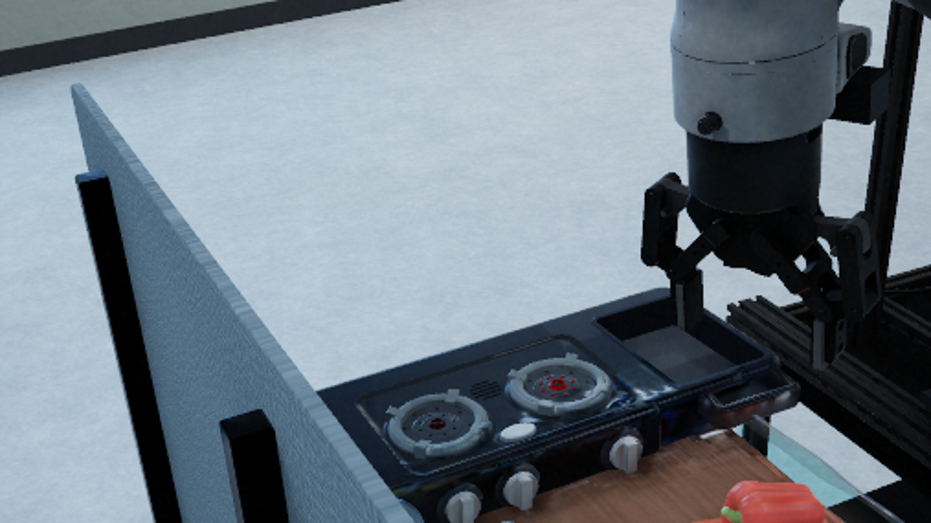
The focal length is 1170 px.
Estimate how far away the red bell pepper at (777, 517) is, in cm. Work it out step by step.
Actual span: about 7.0 cm
Edge pixels: (721, 517), (824, 517)
Apparent span = 824 - 721 = 103 px
Distance from the camera = focal length * actual span / apparent span = 1170 * 7.0 / 103 = 79.5 cm
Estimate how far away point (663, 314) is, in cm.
109.5
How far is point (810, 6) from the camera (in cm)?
60.0
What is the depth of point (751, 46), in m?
0.605
